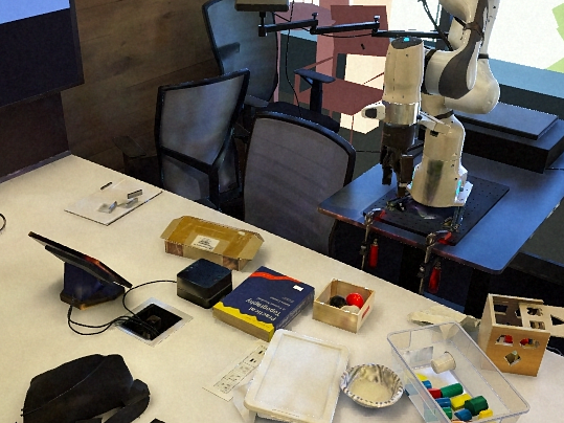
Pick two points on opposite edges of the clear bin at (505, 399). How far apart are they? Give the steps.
True span ≈ 20.8 cm
Edge pixels: (416, 407), (488, 357)
Span in pixels = √((488 − 416)² + (407 − 357)²) = 88 px
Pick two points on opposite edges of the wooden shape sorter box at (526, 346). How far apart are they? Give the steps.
True span ≈ 19.6 cm
Edge pixels: (523, 374), (533, 299)
Span in pixels = √((533 − 523)² + (374 − 299)²) = 76 px
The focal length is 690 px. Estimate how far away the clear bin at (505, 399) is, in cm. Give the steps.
Distance from the camera = focal length × true span / span in pixels = 690 × 20.8 / 88 = 163.1 cm
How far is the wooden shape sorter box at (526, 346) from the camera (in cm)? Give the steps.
Distance from the camera = focal length × true span / span in pixels = 690 × 19.6 / 76 = 177.9 cm
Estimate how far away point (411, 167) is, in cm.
157.8
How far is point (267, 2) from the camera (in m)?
2.166
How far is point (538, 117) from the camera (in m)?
2.521
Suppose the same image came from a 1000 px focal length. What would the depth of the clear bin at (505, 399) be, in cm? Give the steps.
Distance from the camera = focal length × true span / span in pixels = 1000 × 20.8 / 88 = 236.4 cm
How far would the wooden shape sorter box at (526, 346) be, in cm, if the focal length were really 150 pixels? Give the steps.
Distance from the camera = focal length × true span / span in pixels = 150 × 19.6 / 76 = 38.7 cm
